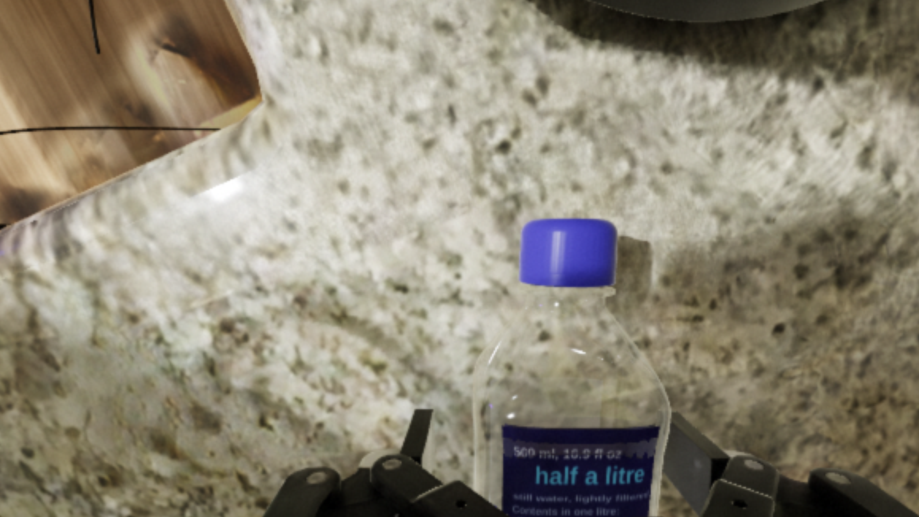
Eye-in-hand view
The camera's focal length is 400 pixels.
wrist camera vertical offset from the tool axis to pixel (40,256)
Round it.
Offset is 3 inches up.
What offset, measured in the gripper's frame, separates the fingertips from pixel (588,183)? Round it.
Head 1 inch to the right, 4 inches up and 0 inches forward.
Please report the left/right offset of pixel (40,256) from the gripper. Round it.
Something like 8 inches to the left.
